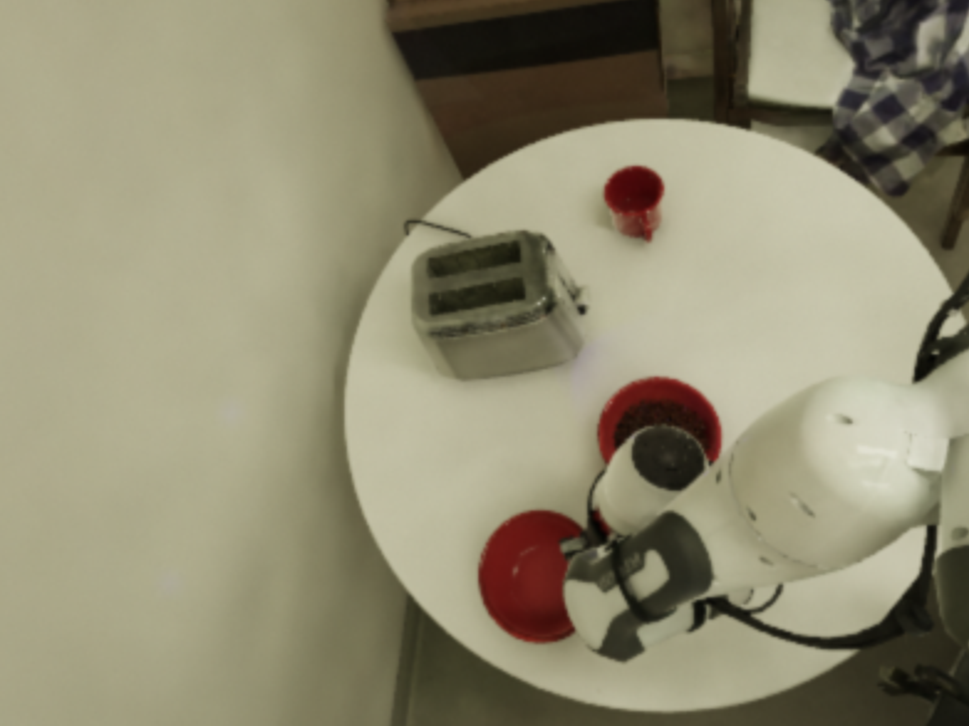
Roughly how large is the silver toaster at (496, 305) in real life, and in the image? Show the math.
Physical span ≈ 27.0 cm
Edges: (411, 320), (589, 290)
Span in the image = √((589 − 411)² + (320 − 290)²) = 181 px
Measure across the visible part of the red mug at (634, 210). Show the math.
Physical span ≈ 11.2 cm
Edges: (634, 166), (634, 237)
Span in the image = 237 − 166 = 71 px
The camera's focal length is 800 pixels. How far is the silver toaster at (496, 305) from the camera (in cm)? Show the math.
Distance = focal length × physical span ÷ span in the image = 800 × 27.0 ÷ 181 = 119.3 cm
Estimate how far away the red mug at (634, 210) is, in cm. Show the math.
Distance = focal length × physical span ÷ span in the image = 800 × 11.2 ÷ 71 = 126.2 cm
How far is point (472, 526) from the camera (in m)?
1.16
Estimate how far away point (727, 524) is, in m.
0.56
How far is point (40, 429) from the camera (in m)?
0.82
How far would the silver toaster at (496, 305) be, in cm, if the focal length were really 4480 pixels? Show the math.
Distance = focal length × physical span ÷ span in the image = 4480 × 27.0 ÷ 181 = 668.3 cm
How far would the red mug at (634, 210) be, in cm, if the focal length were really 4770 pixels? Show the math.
Distance = focal length × physical span ÷ span in the image = 4770 × 11.2 ÷ 71 = 752.5 cm
